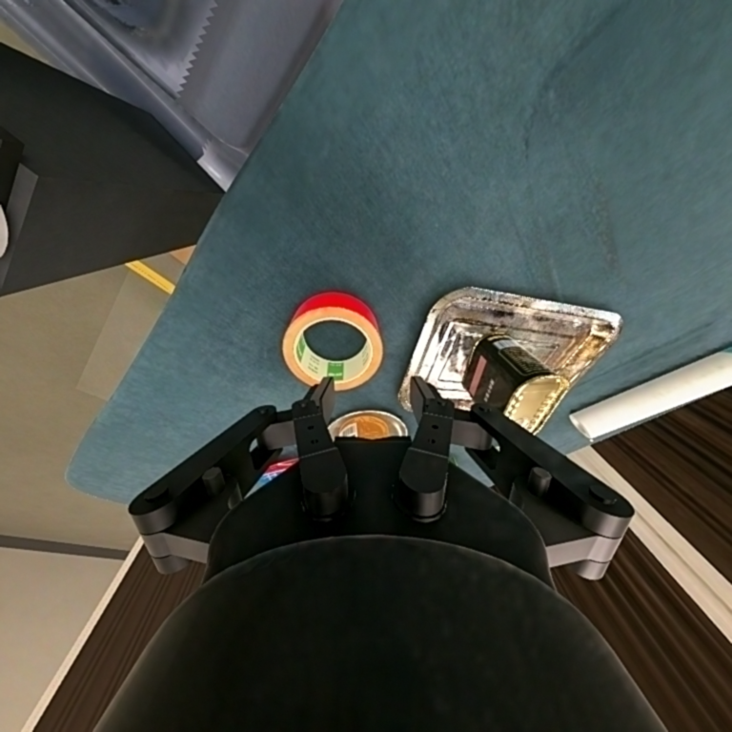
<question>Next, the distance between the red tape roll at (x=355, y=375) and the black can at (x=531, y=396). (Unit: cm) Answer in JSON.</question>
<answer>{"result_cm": 18.3}</answer>
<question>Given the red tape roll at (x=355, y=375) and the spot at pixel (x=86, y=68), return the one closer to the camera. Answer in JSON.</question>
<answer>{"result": "red tape roll at (x=355, y=375)"}</answer>
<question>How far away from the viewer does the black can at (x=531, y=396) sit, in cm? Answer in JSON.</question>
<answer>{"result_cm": 22.1}</answer>
